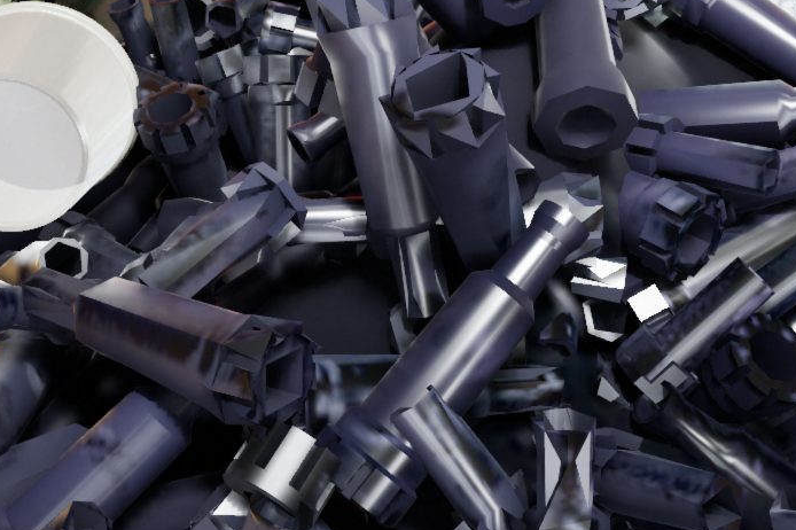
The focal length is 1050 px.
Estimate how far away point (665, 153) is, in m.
0.272
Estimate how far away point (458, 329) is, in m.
0.218
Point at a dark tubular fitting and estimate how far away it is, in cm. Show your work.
Position in the image: (363, 436)
Edge pixels: (345, 495), (568, 211)
Span in pixels = sqrt((568 - 345)^2 + (495 - 211)^2) = 361 px
Real span ≈ 7.5 cm
Depth = focal length * real span / span in pixels = 1050 * 7.5 / 361 = 21.8 cm
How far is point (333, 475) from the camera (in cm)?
20.8
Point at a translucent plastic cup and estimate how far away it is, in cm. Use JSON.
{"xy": [61, 79], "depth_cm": 29.2}
